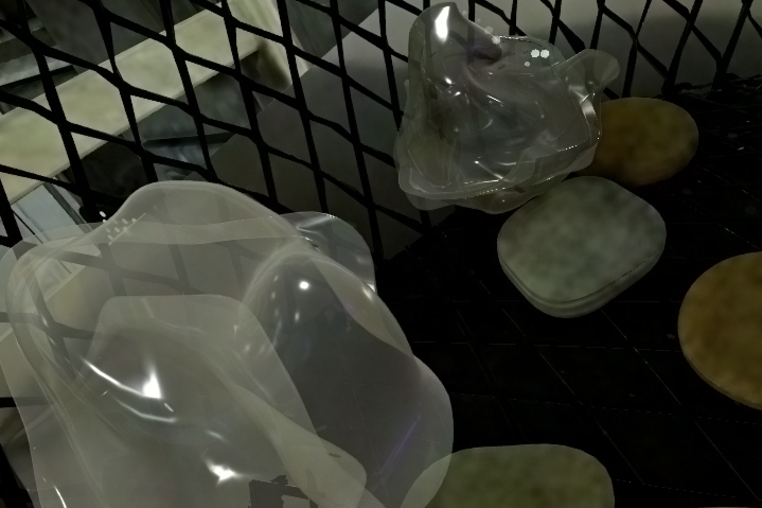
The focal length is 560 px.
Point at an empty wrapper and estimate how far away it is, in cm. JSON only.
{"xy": [278, 458], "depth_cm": 3.8}
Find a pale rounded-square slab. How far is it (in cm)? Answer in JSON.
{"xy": [587, 261], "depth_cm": 8.0}
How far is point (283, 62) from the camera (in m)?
0.463
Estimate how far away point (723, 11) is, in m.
0.158
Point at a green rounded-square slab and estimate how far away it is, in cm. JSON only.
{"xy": [549, 507], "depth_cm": 5.4}
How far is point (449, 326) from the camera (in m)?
0.095
